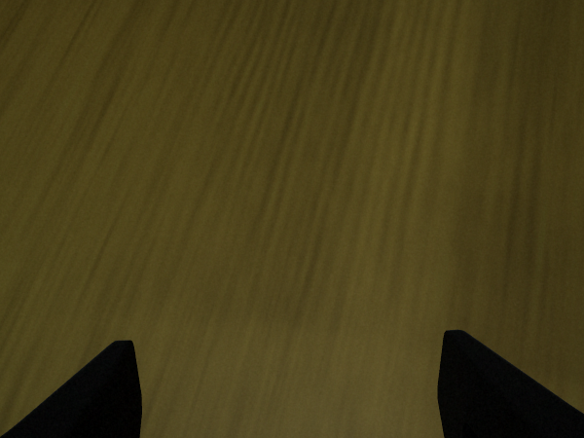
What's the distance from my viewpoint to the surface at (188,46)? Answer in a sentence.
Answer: The estimated depth of the surface at (188,46) from the camera is 24.5 centimetres.
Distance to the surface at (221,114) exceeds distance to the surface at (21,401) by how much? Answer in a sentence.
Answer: With the surface at (21,401) set to zero depth, the surface at (221,114) sits at 4.3 centimetres.
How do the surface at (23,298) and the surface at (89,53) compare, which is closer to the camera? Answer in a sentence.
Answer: Between the surface at (23,298) and the surface at (89,53), the one more in the foreground is the surface at (23,298).
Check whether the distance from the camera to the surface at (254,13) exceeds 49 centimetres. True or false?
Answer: False.
